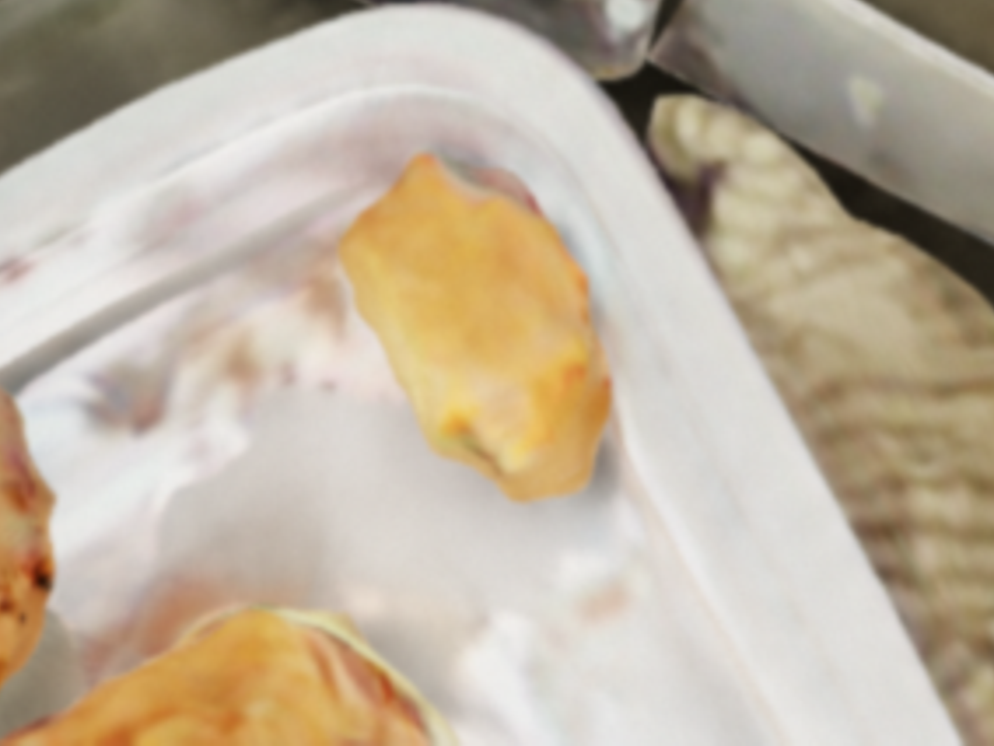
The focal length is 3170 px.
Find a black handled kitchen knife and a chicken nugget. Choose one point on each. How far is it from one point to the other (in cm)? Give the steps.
Black handled kitchen knife: pixel (943, 159), depth ≈ 54.0 cm
Chicken nugget: pixel (481, 365), depth ≈ 50.2 cm
Gap in the image plane ≈ 8.2 cm
Depth gap = 54.0 − 50.2 = 3.8 cm
Straight-line distance = √(gap in the image plane² + depth gap²) = √(8.2² + 3.8²) = 9.0 cm
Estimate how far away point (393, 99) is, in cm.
51.1
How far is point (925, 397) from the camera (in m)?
0.520
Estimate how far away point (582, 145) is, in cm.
50.4
